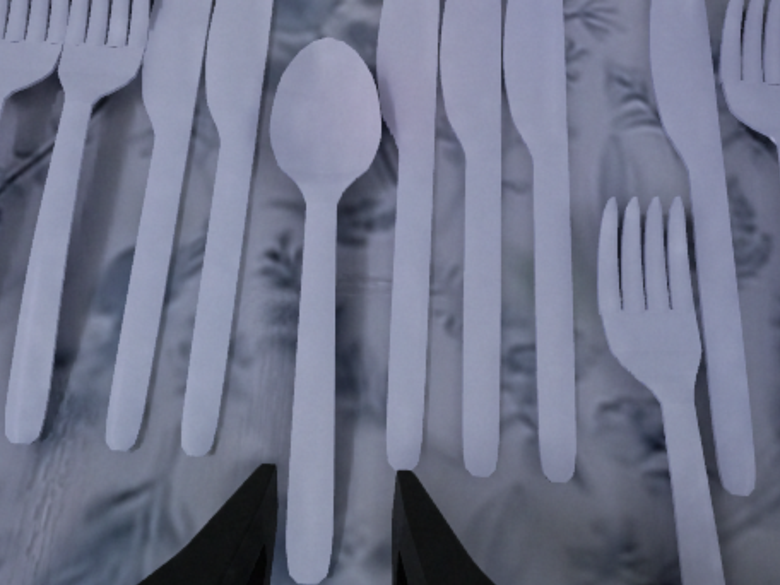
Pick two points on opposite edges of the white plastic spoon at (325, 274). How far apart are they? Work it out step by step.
True size ≈ 15.3 cm
Edges: (325, 37), (325, 576)
Size in pixels = 576 - 37 = 539 px
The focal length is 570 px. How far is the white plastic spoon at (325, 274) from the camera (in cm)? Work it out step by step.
Distance = focal length × true size / size in pixels = 570 × 15.3 / 539 = 16.2 cm
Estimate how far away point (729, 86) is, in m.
0.17
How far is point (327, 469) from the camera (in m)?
0.14
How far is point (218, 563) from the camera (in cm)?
7.4
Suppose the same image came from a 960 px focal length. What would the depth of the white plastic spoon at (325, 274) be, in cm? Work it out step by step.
Distance = focal length × true size / size in pixels = 960 × 15.3 / 539 = 27.3 cm
